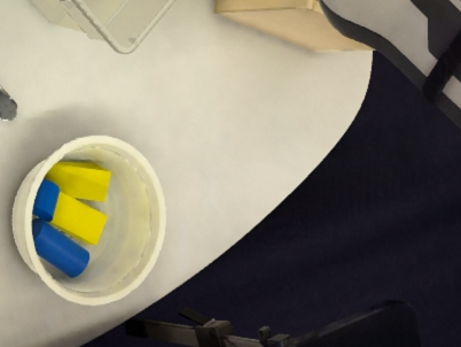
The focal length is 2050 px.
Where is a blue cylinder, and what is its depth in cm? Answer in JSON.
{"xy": [51, 239], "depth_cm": 185.2}
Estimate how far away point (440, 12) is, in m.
1.39
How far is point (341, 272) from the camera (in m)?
3.11
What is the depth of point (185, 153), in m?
1.99
